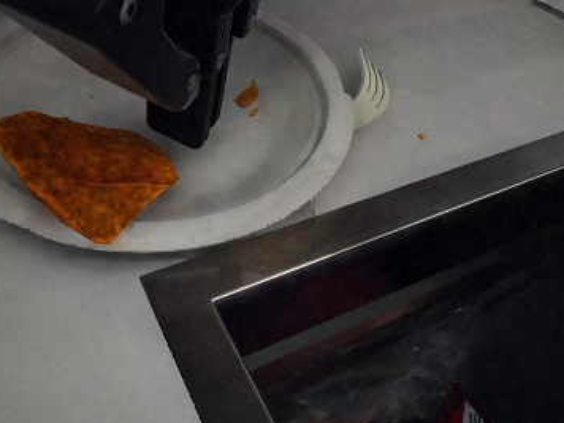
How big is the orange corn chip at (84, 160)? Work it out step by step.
Real span ≈ 4.2 cm
Endpoints: (35, 111), (138, 213)
Span in pixels = √((138 - 35)² + (213 - 111)²) = 145 px
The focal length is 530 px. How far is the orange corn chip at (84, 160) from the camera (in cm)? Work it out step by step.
Depth = focal length · real span / span in pixels = 530 · 4.2 / 145 = 15.4 cm
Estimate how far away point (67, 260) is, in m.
0.16
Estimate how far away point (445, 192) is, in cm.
19.5
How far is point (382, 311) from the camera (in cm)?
46.6
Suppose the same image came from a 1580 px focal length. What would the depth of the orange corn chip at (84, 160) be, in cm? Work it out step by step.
Depth = focal length · real span / span in pixels = 1580 · 4.2 / 145 = 45.8 cm
